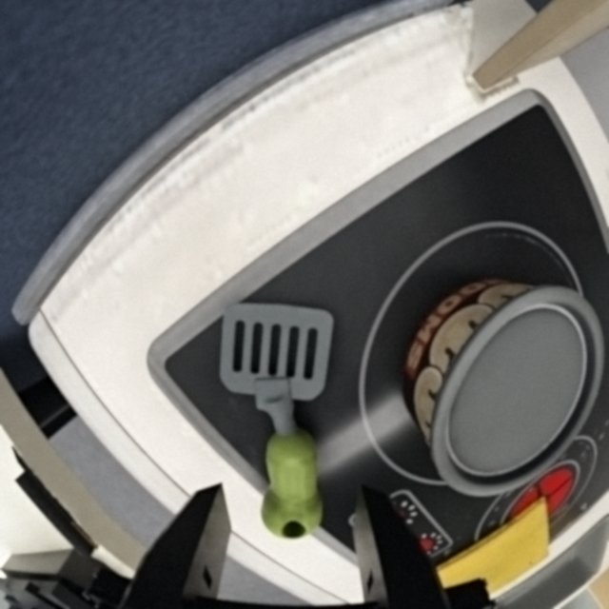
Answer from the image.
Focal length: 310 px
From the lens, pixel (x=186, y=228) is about 92 mm away.
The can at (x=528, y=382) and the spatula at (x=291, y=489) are 81 mm apart.
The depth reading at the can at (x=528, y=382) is 69 mm.
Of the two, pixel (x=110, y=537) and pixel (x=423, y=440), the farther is pixel (x=110, y=537).
